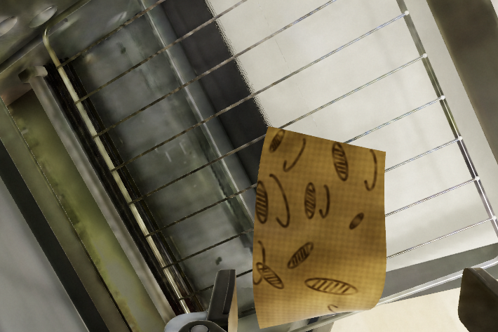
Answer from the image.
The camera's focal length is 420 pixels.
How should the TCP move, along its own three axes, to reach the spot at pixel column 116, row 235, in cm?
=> Go 14.7 cm to the left, 3.6 cm down and 14.8 cm forward.
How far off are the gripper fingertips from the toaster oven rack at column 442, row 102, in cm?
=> That's about 11.9 cm.
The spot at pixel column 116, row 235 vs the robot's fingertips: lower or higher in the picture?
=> The spot at pixel column 116, row 235 is higher in the picture.
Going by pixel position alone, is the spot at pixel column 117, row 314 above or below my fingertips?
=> The spot at pixel column 117, row 314 appears below the fingertips in the picture.
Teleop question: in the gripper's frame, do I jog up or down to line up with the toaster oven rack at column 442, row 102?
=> It's up in the gripper's frame.
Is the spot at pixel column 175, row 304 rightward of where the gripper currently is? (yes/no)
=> No.
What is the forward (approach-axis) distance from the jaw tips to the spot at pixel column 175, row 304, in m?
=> 0.150 m ahead.
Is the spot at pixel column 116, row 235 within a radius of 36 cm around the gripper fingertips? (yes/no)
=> Yes.
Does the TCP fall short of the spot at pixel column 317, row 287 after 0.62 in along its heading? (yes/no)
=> Yes.
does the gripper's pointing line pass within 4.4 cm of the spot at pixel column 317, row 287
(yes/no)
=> Yes.
